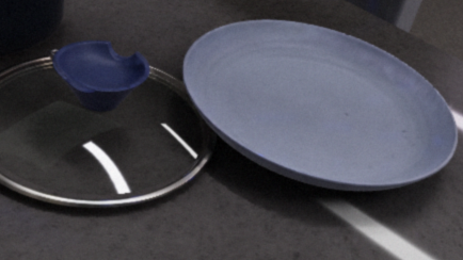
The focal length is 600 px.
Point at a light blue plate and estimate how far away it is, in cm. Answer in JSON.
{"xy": [267, 68], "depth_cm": 52.9}
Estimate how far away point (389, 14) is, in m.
1.078
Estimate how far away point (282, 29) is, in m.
0.566
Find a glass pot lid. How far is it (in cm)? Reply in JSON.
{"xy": [19, 114], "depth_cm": 39.2}
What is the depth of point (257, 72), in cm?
52.0
